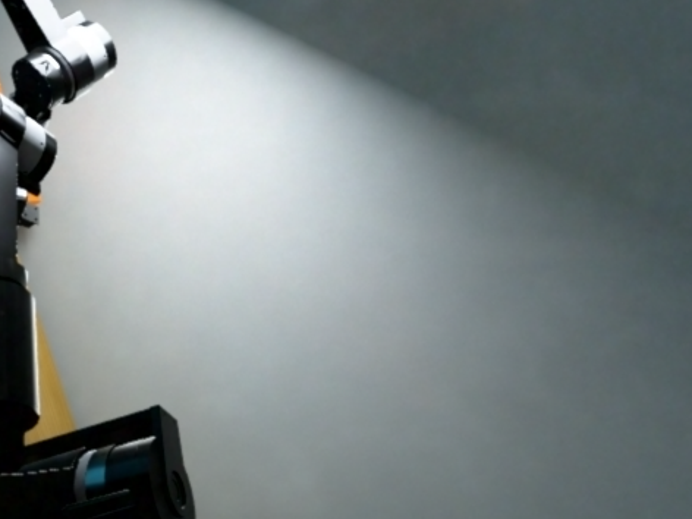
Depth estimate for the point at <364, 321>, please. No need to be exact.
110 centimeters.

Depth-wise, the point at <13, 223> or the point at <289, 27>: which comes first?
The point at <13, 223>.

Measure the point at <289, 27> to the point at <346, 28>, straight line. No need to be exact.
8 centimeters.

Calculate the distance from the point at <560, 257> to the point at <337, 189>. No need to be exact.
28 centimeters.

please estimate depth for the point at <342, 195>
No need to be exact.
111 centimeters.

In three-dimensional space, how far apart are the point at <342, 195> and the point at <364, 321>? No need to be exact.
16 centimeters.

